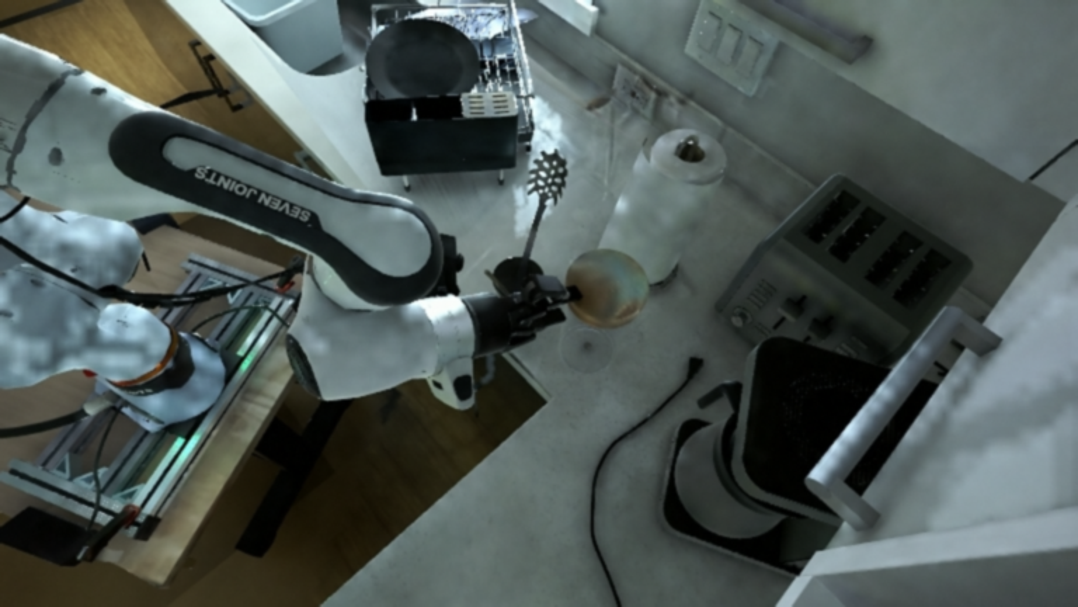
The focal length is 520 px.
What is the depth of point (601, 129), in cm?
120.1
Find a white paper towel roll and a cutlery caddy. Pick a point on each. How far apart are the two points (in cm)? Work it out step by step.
White paper towel roll: pixel (659, 193), depth: about 78.4 cm
Cutlery caddy: pixel (441, 131), depth: about 93.8 cm
Gap across the image: about 38.3 cm
Depth gap = 93.8 - 78.4 = 15.4 cm
Distance = sqrt(gap across the image^2 + depth gap^2) = sqrt(38.3^2 + 15.4^2) = 41.3 cm
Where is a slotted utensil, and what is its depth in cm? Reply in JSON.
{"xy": [520, 274], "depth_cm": 83.5}
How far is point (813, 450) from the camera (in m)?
0.51
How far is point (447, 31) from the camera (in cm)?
109.2
